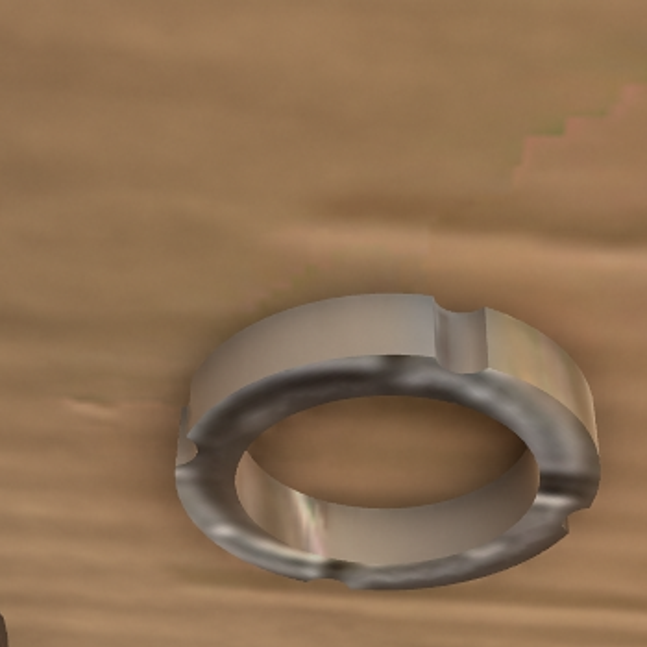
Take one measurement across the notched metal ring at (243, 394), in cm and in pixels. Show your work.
Actual size ≈ 3.8 cm
Opposite edges: (177, 441), (597, 441)
Size in the image = 597 - 177 = 420 px
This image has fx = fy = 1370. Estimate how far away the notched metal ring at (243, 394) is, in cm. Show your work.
Distance = focal length * actual size / size in the image = 1370 * 3.8 / 420 = 12.4 cm
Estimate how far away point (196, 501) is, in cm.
12.8
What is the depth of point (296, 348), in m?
0.11
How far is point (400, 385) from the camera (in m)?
0.11
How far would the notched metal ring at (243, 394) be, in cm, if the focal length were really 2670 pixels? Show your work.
Distance = focal length * actual size / size in the image = 2670 * 3.8 / 420 = 24.2 cm
